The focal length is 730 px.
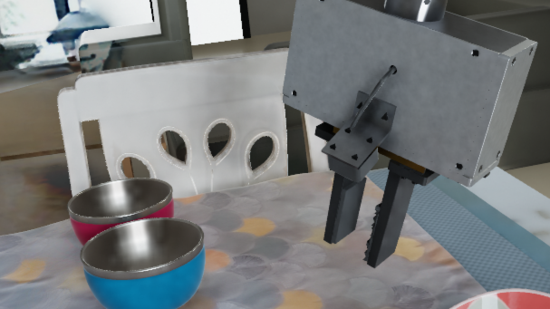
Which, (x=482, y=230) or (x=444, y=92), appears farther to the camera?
(x=482, y=230)

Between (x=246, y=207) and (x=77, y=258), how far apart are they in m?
0.226

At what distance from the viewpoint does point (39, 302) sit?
777 mm

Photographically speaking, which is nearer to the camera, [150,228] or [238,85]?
[150,228]

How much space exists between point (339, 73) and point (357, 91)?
1.6cm

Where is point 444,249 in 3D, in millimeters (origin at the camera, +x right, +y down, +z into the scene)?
(183, 103, 793)

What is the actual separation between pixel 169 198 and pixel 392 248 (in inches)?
15.58

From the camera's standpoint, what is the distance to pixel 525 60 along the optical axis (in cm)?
41.5

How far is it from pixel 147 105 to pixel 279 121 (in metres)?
0.199

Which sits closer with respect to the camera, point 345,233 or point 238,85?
point 345,233

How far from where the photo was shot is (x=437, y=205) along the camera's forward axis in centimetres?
91.3

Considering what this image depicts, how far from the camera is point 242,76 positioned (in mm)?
1103

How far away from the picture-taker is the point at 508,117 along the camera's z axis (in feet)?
1.431

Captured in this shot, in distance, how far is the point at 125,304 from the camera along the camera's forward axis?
0.696m

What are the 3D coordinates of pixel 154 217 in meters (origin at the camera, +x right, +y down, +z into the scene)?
(-0.130, 0.068, 0.794)

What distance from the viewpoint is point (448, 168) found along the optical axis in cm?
43.5

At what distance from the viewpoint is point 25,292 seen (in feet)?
2.636

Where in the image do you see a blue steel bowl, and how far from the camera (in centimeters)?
(140, 280), 68.3 centimeters
